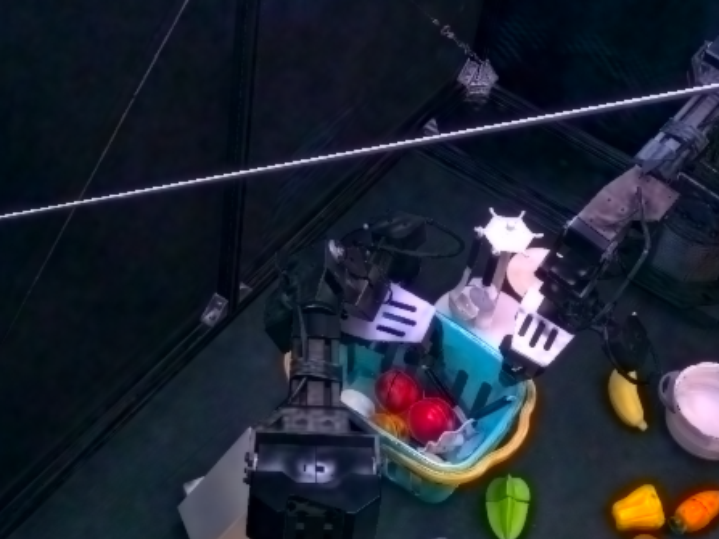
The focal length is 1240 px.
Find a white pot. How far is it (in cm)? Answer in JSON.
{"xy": [697, 407], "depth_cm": 161.7}
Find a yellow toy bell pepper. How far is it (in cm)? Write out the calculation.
Position in the image: (642, 514)
Edge pixels: (614, 514), (659, 501)
Span in pixels = sqrt((659 - 614)**2 + (514 - 501)**2) = 47 px
Real span ~ 5.4 cm
Distance from the camera = focal length * real span / span in pixels = 1240 * 5.4 / 47 = 142.5 cm
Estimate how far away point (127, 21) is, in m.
1.078
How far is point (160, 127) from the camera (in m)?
1.216
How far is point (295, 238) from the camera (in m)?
1.650
